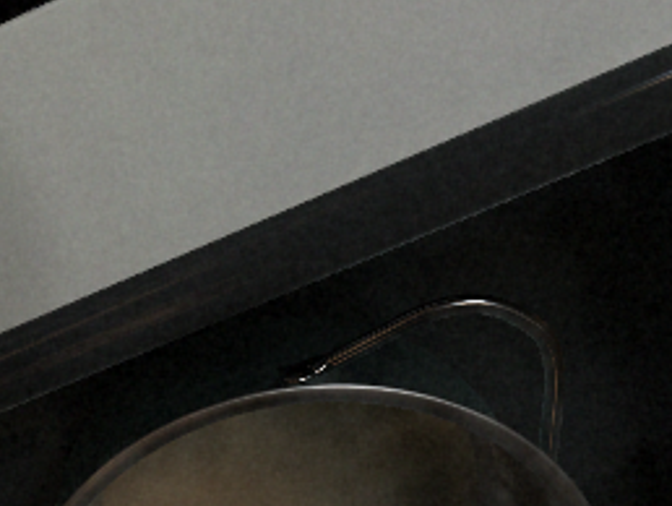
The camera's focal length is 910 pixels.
Of the two, the point at (x=298, y=181) and the point at (x=527, y=322), which is closest to the camera?
A. the point at (x=527, y=322)
B. the point at (x=298, y=181)
B
Of the two, the point at (x=139, y=11) and the point at (x=566, y=356), which is closest to the camera?
A. the point at (x=566, y=356)
B. the point at (x=139, y=11)
B
From where this photo was taken, how far away is the point at (x=574, y=63)?
A. 9.8 cm
B. 14.0 cm
B
what's the real distance the point at (x=652, y=14) to the point at (x=566, y=356)
A. 21.7 cm
B. 10.6 cm
B
Let me check the distance from the point at (x=574, y=63) to the point at (x=139, y=11).
A. 6.2 cm
B. 3.3 cm
A
